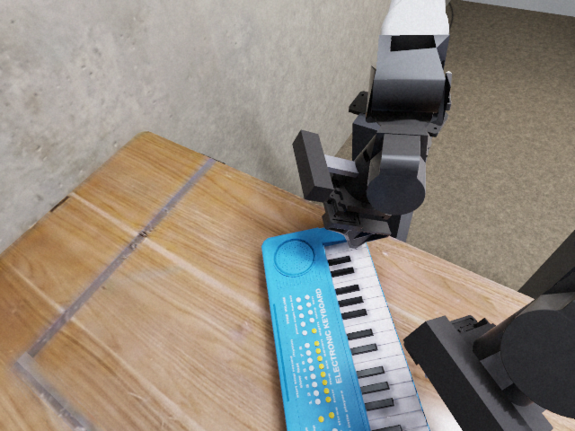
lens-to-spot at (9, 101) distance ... 62.4 cm
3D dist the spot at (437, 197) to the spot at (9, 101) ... 158.0 cm
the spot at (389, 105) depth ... 37.7 cm
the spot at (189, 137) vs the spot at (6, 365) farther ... the spot at (189, 137)
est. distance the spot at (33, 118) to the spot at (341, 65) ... 125.5 cm
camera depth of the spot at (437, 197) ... 169.2 cm
